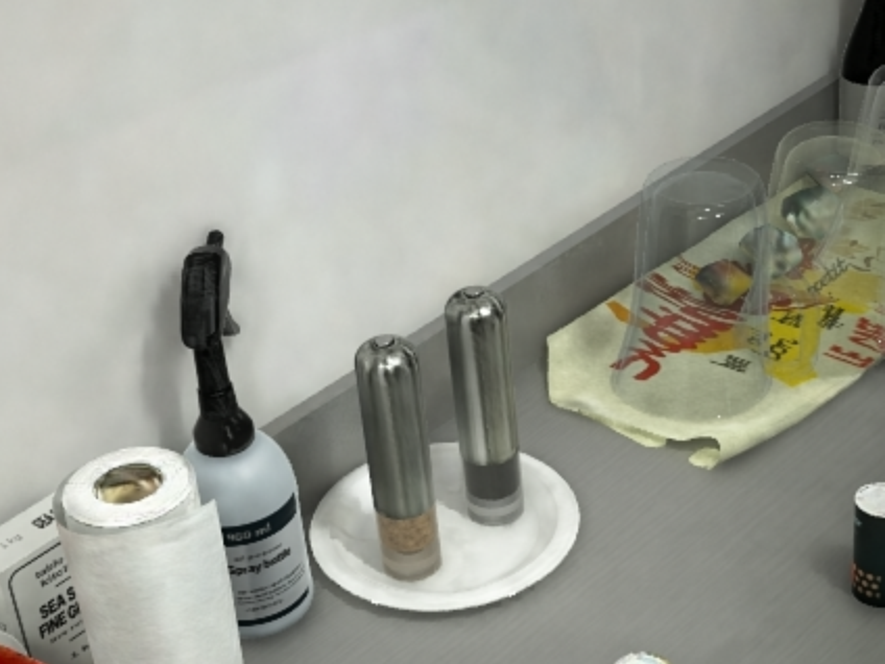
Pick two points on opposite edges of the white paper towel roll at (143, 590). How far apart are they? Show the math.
Real span ≈ 9.5 cm
Opposite edges: (79, 603), (229, 573)
Apparent span = √((229 − 79)² + (603 − 573)²) = 153 px
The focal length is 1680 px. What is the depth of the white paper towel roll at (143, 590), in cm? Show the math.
Distance = focal length × real span / apparent span = 1680 × 9.5 / 153 = 104.3 cm
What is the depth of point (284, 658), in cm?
130.3
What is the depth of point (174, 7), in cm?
121.4
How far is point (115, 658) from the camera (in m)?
1.059
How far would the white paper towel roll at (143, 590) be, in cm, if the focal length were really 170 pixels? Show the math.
Distance = focal length × real span / apparent span = 170 × 9.5 / 153 = 10.6 cm
